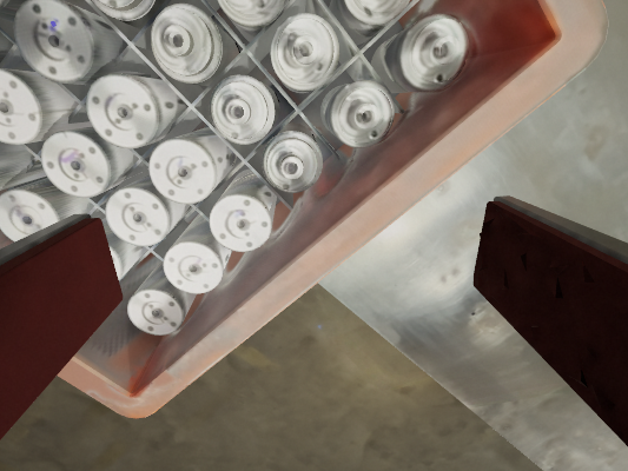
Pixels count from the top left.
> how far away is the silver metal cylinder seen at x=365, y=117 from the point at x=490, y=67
~66 millimeters
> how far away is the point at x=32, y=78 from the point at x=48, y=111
~19 millimeters
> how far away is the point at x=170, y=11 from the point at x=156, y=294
~168 millimeters
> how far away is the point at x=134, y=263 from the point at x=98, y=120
~103 millimeters
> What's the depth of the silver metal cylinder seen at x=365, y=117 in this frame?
~190 millimeters
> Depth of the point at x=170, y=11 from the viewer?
~167 millimeters
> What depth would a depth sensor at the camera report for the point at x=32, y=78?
~176 millimeters
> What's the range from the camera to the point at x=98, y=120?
~177 millimeters
